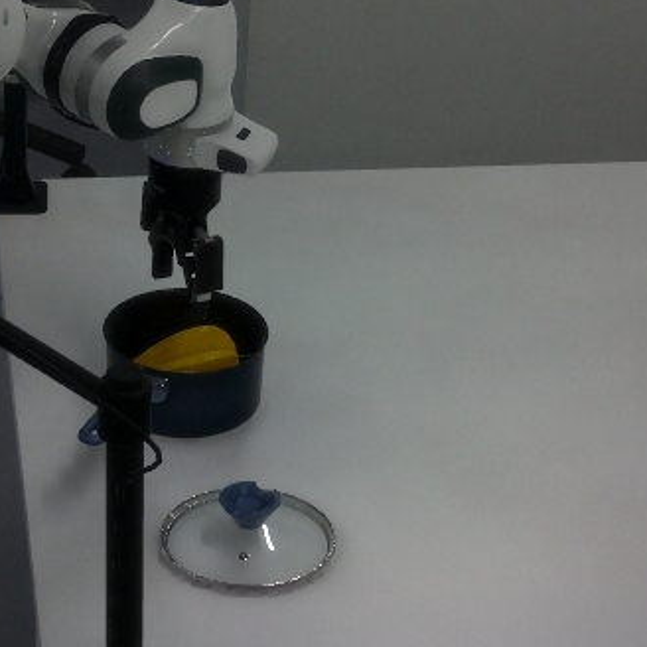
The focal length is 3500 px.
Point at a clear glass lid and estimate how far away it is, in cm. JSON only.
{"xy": [208, 527], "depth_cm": 342.7}
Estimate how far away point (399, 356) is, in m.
3.765
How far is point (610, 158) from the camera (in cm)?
471.9
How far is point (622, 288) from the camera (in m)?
3.904
